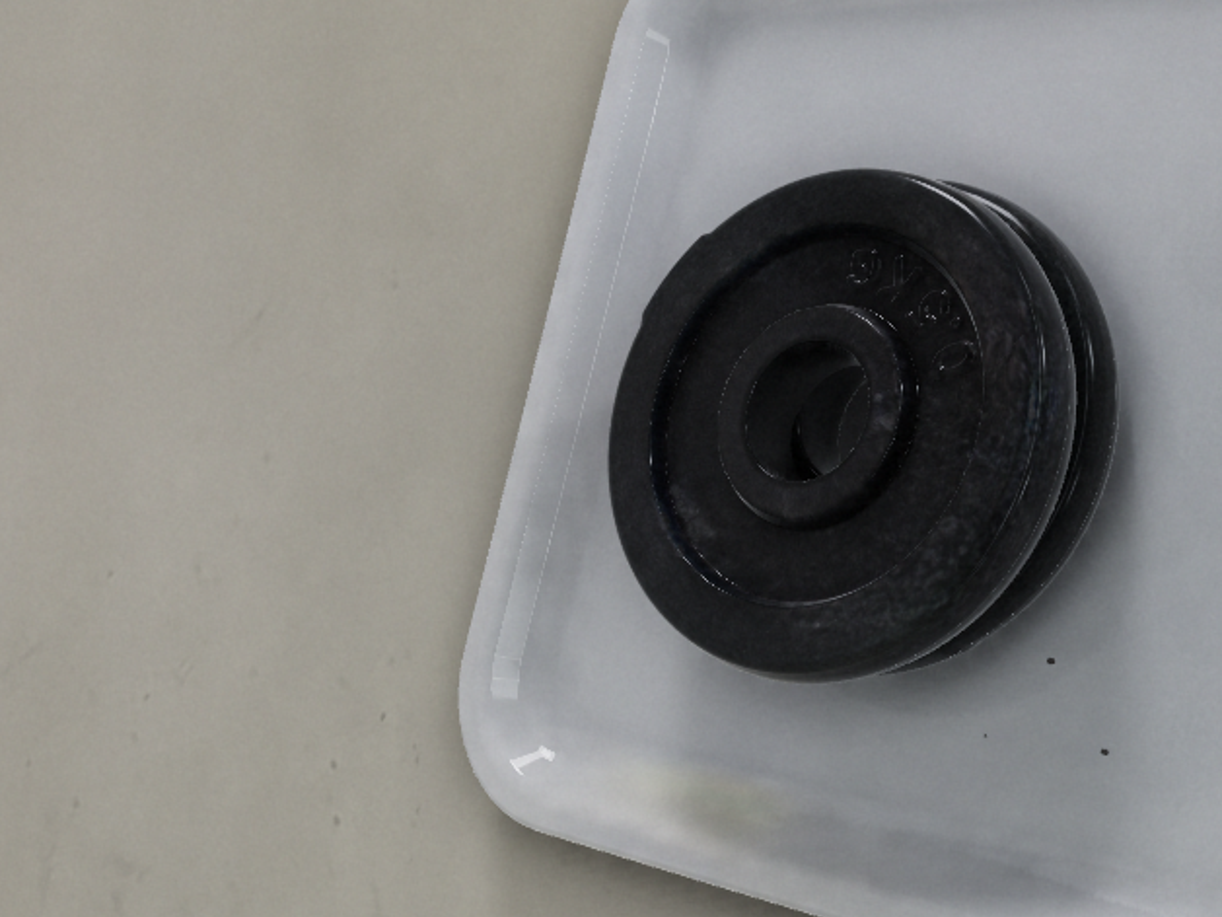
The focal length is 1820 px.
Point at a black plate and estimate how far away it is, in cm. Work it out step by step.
Pixel: (870, 296)
Endpoints: (759, 677), (925, 177)
Apparent span = √((925 - 759)² + (677 - 177)²) = 527 px
True span ≈ 9.2 cm
Depth = focal length · true span / apparent span = 1820 · 9.2 / 527 = 31.8 cm
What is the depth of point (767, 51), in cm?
38.9
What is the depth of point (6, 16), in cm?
57.5
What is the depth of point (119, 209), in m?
0.515
